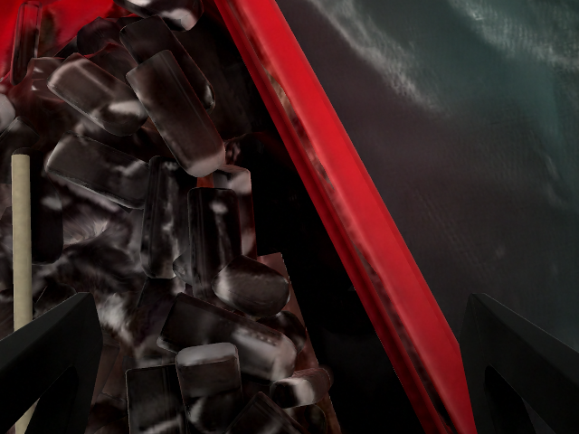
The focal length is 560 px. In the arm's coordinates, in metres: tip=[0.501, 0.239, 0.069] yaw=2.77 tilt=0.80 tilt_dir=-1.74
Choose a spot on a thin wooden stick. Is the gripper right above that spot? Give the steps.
Thin wooden stick: pixel (23, 255)
Spot straight below the gripper: (338, 325)
Gap right in the image ≈ -0.104 m
Gap up in the image ≈ 0.024 m
Image right, in the arm's axes = (cos(yaw), sin(yaw)) = (cos(2.77), sin(2.77)) = (-0.932, 0.363)
Image up, in the arm's axes = (-sin(yaw), cos(yaw)) = (-0.363, -0.932)
Move = gap right × image right + gap up × image up = -0.104 × (-0.932, 0.363) + 0.024 × (-0.363, -0.932) = (0.088, -0.060) m
Goal = tip + move = (0.501, 0.239) + (0.088, -0.060) = (0.589, 0.179) m
Length of the move = √(0.088² + (-0.060)²) = 0.107 m
Lined up (within 0.02 m)? 0.107 ≥ 0.02, so no
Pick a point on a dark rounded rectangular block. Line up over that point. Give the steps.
Dark rounded rectangular block: pixel (180, 117)
Spot straight below the gripper: (338, 325)
Gap right in the image ≈ -0.048 m
Gap up in the image ≈ 0.070 m
Image right, in the arm's axes = (cos(yaw), sin(yaw)) = (cos(2.77), sin(2.77)) = (-0.932, 0.363)
Image up, in the arm's axes = (-sin(yaw), cos(yaw)) = (-0.363, -0.932)
Move = gap right × image right + gap up × image up = -0.048 × (-0.932, 0.363) + 0.070 × (-0.363, -0.932) = (0.019, -0.083) m
Goal = tip + move = (0.501, 0.239) + (0.019, -0.083) = (0.520, 0.156) m
Length of the move = √(0.019² + (-0.083)²) = 0.085 m
Already lined up (within 0.02 m)? 0.085 ≥ 0.02, so no
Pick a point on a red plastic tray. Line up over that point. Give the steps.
Red plastic tray: pixel (340, 193)
Spot straight below the gripper: (338, 325)
Gap right in the image ≈ 0.008 m
Gap up in the image ≈ 0.038 m
Image right, in the arm's axes = (cos(yaw), sin(yaw)) = (cos(2.77), sin(2.77)) = (-0.932, 0.363)
Image up, in the arm's axes = (-sin(yaw), cos(yaw)) = (-0.363, -0.932)
Move = gap right × image right + gap up × image up = 0.008 × (-0.932, 0.363) + 0.038 × (-0.363, -0.932) = (-0.021, -0.033) m
Goal = tip + move = (0.501, 0.239) + (-0.021, -0.033) = (0.480, 0.206) m
Length of the move = √((-0.021)² + (-0.033)²) = 0.039 m
Already lined up (within 0.02 m)? 0.039 ≥ 0.02, so no
